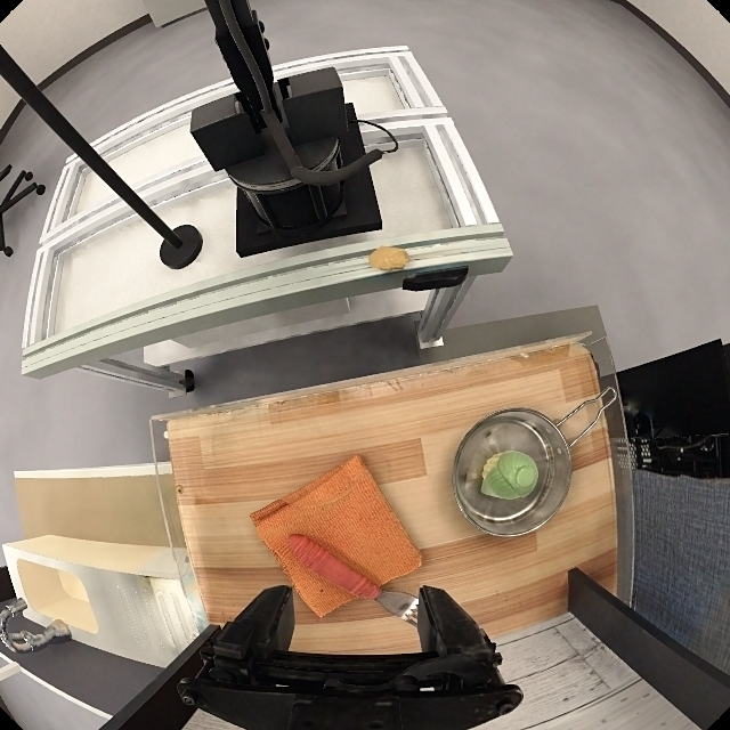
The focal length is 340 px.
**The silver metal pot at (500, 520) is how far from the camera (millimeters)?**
Its depth is about 240 millimeters.

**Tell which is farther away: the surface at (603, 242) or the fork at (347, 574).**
It would be the surface at (603, 242).

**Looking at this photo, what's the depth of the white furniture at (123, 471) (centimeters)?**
Looks like 34.1 centimeters.

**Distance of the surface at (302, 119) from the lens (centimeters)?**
Close to 19.6 centimeters.

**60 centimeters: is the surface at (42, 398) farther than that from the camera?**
Yes.

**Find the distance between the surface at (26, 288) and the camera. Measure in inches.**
It's 36.8 inches away.

